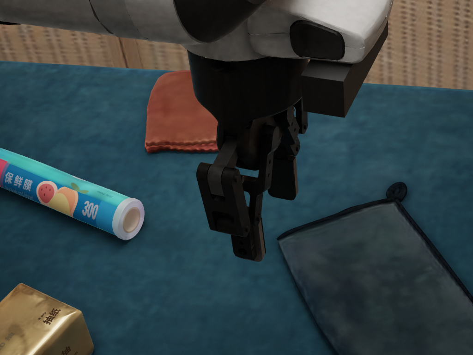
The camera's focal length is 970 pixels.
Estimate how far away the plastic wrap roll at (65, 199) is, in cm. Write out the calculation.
True span ≈ 4.6 cm
Endpoints: (61, 212), (74, 176)
Span in pixels = √((74 - 61)² + (212 - 176)²) = 38 px
Distance from the camera = focal length · true span / span in pixels = 970 · 4.6 / 38 = 117.4 cm
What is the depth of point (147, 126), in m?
1.287
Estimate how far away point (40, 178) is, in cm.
118.1
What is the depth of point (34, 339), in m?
0.953
